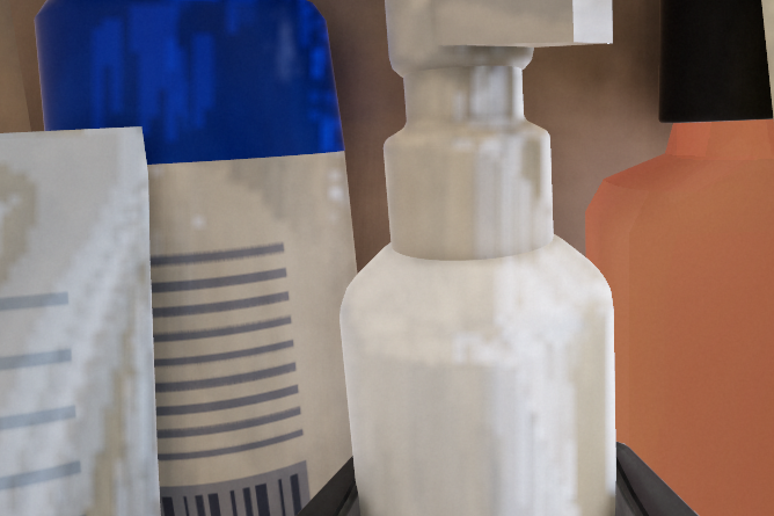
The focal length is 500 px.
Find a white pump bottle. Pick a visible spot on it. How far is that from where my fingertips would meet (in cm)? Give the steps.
Where the fingertips would meet: pixel (486, 479), depth ≈ 8.9 cm
White pump bottle: pixel (455, 482), depth ≈ 6.1 cm
Forward = object depth - fingertip depth = 6.1 - 8.9 = -2.8 cm
Right of the fingertips ≈ -0.5 cm
Down from the fingertips ≈ -1.6 cm
Distance = √(forward² + right² + down²) = √((-2.8)² + (-0.5)² + (-1.6)²) = 3.3 cm
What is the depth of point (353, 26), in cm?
13.0
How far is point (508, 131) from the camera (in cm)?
6.5
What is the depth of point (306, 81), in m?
0.097
